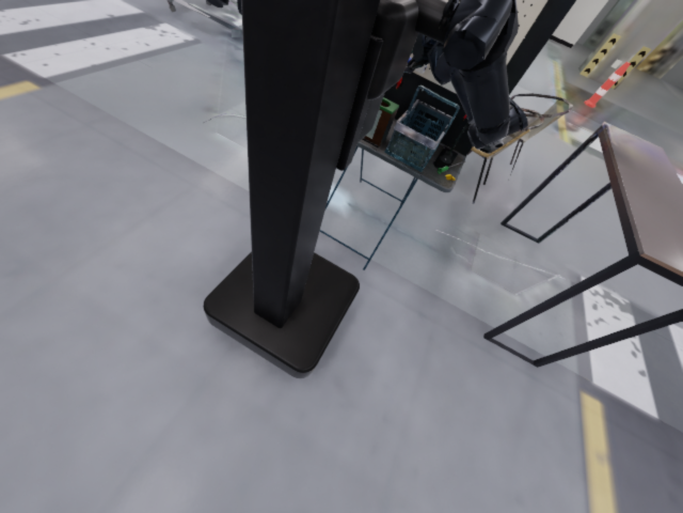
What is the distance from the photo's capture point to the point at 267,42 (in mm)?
420

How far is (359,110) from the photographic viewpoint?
0.603 m

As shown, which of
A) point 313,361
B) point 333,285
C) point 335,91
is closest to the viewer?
point 335,91

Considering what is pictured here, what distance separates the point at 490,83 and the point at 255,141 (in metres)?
0.515

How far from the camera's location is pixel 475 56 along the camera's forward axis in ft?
1.749

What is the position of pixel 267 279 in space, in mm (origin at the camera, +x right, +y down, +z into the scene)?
(-255, 79, 964)

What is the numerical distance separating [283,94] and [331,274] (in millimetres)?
1064

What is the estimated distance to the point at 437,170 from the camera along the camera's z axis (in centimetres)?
133.0

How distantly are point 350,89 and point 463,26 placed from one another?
0.229m

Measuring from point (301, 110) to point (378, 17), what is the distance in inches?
8.47

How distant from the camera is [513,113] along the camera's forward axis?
73.9cm

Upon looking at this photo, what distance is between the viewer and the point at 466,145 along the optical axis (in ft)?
4.677

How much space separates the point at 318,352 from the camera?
122.0 centimetres

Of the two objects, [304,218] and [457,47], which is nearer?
[457,47]

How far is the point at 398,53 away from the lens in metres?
0.563

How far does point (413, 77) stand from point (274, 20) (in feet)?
3.834

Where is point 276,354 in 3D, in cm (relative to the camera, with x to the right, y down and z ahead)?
(-27.1, 41.0, 117.6)

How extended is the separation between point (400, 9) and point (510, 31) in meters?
0.250

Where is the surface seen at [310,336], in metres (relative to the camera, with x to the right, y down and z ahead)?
(-0.141, 0.355, 1.252)

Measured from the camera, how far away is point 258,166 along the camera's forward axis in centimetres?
60.8

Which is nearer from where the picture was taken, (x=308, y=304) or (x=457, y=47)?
(x=457, y=47)

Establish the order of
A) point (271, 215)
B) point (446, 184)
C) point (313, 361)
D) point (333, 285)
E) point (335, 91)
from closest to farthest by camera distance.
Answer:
point (335, 91)
point (271, 215)
point (313, 361)
point (446, 184)
point (333, 285)

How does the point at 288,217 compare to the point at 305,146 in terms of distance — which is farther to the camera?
the point at 288,217
